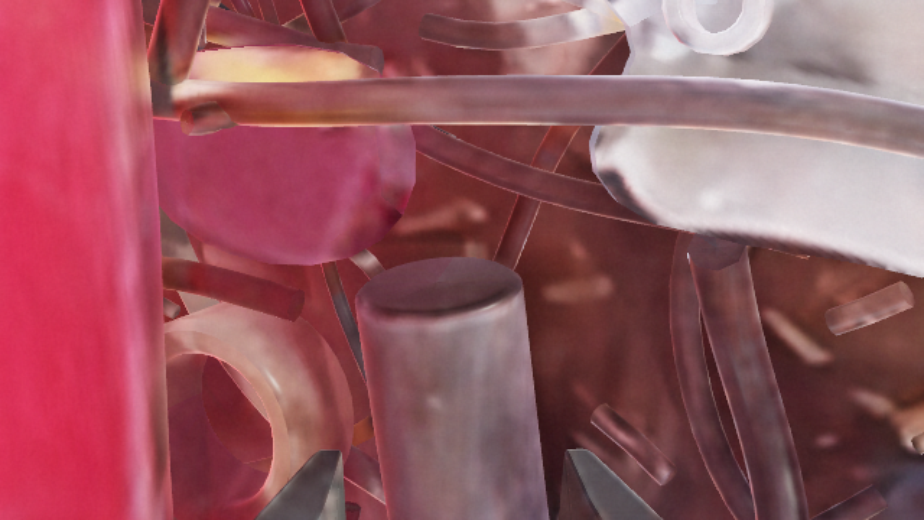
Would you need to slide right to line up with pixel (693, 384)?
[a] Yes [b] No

[a]

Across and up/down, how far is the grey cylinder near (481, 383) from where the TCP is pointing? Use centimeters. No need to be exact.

right 0 cm and up 1 cm

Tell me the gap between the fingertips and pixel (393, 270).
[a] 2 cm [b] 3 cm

[b]

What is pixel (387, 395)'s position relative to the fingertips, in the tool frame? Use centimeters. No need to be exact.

left 1 cm, up 1 cm and forward 1 cm

